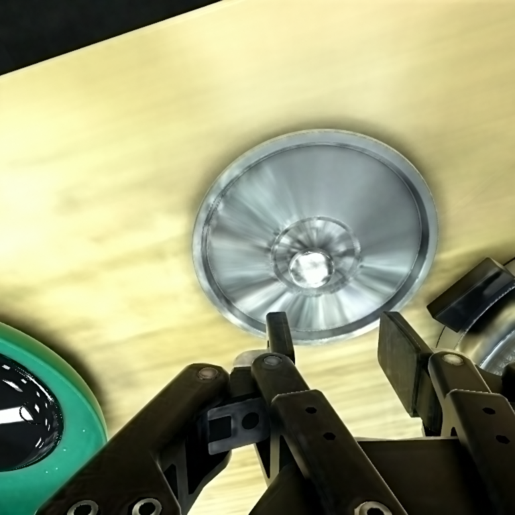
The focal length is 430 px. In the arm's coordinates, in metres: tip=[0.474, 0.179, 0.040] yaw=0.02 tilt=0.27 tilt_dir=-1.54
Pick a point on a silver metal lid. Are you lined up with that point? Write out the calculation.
Silver metal lid: at (318, 249)
Spot straight below the gripper: (317, 275)
Error right in the image ≈ -0.001 m
Error up in the image ≈ 0.013 m
Image right, in the arm's axes = (cos(yaw), sin(yaw)) = (cos(0.02), sin(0.02)) = (1.000, 0.020)
Image up, in the arm's axes = (-sin(yaw), cos(yaw)) = (-0.020, 1.000)
Move = error right × image right + error up × image up = -0.001 × (1.000, 0.020) + 0.013 × (-0.020, 1.000) = (-0.001, 0.013) m
Goal = tip + move = (0.474, 0.179) + (-0.001, 0.013) = (0.473, 0.192) m
Length of the move = √((-0.001)² + 0.013²) = 0.013 m
Lined up (within 0.02 m)? 0.013 < 0.02, so yes
